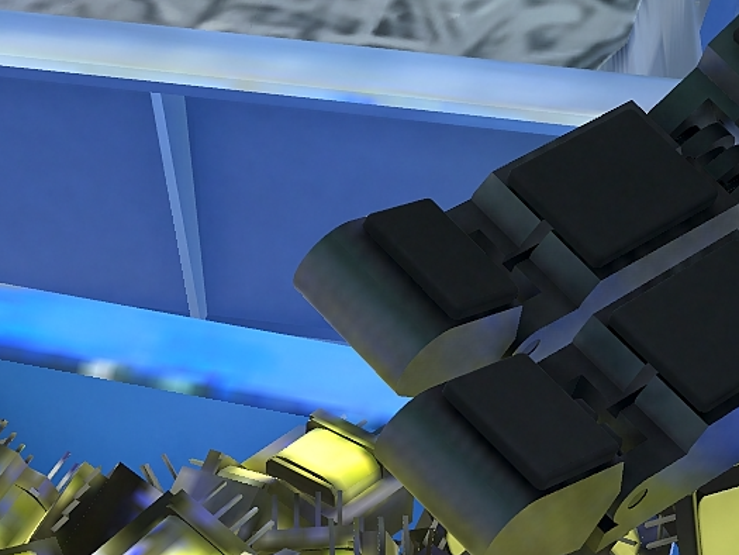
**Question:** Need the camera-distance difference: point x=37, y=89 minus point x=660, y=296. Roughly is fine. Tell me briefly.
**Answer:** Close to 0.19 meters.

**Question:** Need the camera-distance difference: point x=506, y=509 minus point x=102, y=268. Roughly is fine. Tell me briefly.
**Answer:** Close to -0.26 meters.

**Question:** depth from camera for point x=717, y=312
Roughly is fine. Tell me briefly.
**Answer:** It's 0.50 meters away.

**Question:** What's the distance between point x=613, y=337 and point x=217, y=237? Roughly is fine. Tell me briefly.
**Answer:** ~0.22 meters

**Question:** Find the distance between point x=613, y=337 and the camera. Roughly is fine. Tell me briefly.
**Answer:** I'd estimate 0.50 meters.

